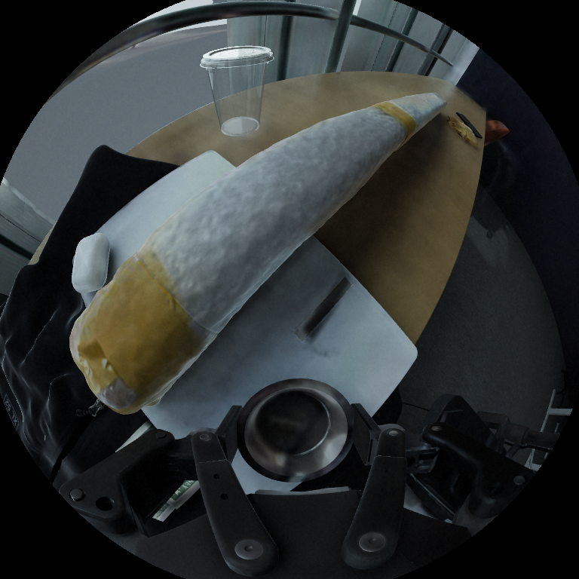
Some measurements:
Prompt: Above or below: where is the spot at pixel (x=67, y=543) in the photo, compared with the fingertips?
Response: below

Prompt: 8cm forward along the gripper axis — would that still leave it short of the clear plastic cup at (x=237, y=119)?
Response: no

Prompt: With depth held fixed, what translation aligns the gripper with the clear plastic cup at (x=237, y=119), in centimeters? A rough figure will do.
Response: left: 7cm / up: 30cm

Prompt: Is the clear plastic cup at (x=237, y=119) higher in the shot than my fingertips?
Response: yes

